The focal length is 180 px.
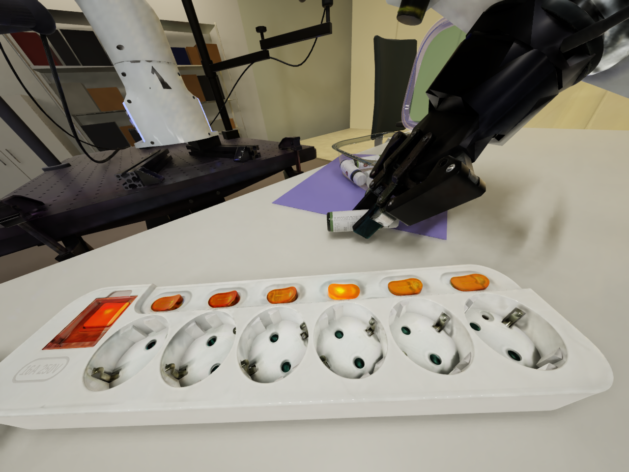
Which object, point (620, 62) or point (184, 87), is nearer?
point (620, 62)

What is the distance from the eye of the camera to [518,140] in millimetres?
480

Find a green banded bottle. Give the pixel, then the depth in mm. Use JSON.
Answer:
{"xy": [346, 219], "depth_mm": 202}

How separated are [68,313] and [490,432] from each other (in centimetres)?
26.8

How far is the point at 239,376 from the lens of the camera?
88 millimetres

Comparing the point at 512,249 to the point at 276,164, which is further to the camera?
the point at 276,164

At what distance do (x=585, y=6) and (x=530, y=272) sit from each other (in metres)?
0.175

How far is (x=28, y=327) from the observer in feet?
0.546

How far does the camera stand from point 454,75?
0.410ft

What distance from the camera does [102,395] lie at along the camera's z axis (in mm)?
87

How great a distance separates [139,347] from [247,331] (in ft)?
0.256

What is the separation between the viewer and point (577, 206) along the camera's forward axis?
234 mm

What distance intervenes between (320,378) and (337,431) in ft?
0.136

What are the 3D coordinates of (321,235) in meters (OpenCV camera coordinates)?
(0.009, 0.000, 0.234)

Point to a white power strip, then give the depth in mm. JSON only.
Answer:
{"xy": [150, 355], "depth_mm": 116}

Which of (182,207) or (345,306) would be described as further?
(182,207)

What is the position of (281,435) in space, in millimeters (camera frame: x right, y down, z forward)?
(-18, 108, 98)

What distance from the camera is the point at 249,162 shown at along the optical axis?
0.443 metres

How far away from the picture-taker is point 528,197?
26.0 cm
